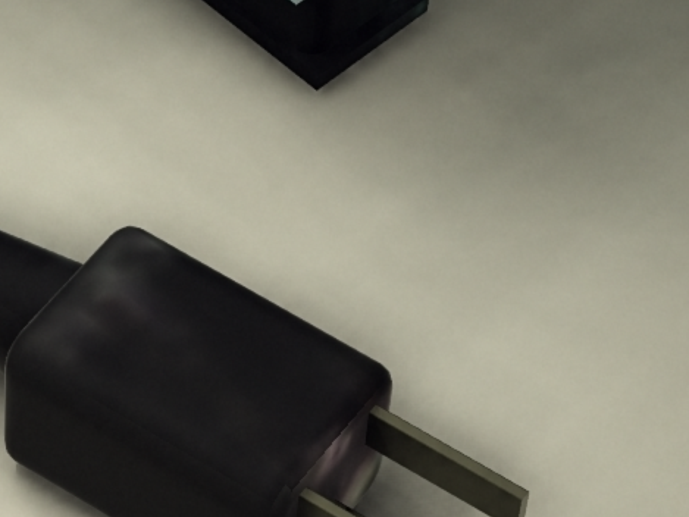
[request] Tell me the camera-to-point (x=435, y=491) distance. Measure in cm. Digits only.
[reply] 42.1
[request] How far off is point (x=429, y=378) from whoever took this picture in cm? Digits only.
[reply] 43.1
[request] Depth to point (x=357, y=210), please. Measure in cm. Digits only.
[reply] 44.5
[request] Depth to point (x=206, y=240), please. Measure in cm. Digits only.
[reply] 44.0
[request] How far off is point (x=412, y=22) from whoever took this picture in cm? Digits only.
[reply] 46.3
